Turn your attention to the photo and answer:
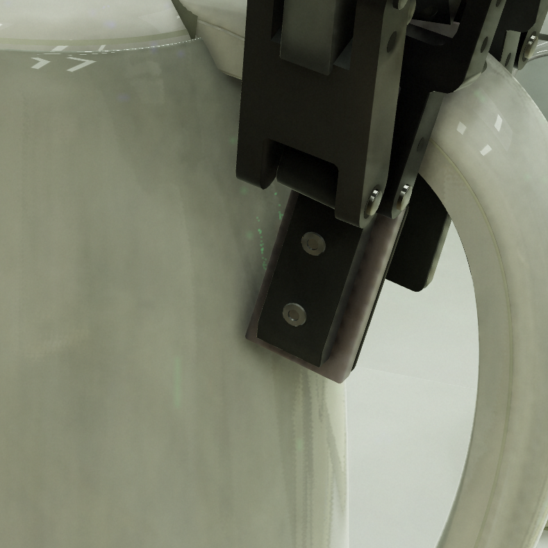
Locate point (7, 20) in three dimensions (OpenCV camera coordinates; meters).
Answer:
(-0.049, -0.046, 0.517)

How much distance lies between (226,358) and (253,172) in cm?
5.6

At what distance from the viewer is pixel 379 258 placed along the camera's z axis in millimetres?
525

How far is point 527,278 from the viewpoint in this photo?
525 millimetres

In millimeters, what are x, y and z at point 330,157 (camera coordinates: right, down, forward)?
(10, -20, 487)

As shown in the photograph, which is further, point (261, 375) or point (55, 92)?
point (261, 375)

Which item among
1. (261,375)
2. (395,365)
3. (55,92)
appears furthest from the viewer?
(395,365)

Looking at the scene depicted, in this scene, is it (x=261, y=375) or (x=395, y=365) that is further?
(x=395, y=365)

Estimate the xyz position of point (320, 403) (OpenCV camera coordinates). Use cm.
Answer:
(0.9, 2.6, 57.4)

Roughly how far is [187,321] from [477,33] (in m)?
0.08

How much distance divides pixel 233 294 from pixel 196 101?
0.125ft

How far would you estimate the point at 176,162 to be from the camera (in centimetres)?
52.8

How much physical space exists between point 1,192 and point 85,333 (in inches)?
1.21

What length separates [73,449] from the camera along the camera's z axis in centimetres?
53.1

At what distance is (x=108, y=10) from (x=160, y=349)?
64 mm

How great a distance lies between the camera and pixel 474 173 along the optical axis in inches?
20.48

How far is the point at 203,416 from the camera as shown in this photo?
1.779 feet

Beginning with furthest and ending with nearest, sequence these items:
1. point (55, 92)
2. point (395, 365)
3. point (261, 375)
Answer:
point (395, 365)
point (261, 375)
point (55, 92)

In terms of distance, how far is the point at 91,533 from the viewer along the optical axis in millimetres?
538

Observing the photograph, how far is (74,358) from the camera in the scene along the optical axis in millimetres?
526

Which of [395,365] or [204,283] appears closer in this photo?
[204,283]

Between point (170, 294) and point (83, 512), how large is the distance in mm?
45

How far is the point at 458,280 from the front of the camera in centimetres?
122.2
